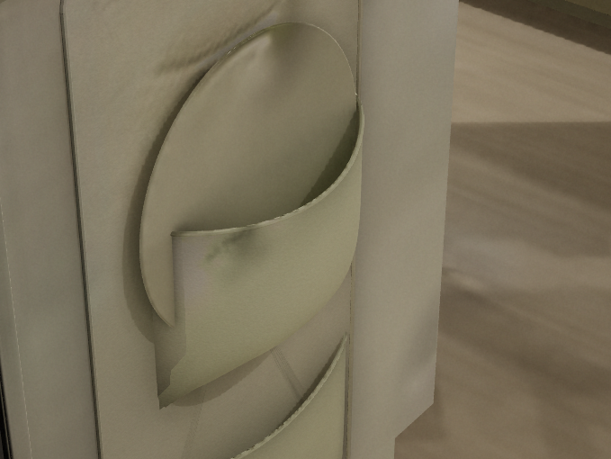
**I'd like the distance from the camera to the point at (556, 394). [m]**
2.15

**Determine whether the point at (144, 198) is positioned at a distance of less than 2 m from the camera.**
yep

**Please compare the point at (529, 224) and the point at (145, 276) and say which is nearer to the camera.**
point at (145, 276)

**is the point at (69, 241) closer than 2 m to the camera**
yep

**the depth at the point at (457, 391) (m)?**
2.15

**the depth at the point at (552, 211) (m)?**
2.48

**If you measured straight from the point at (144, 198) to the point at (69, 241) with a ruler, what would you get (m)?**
0.08

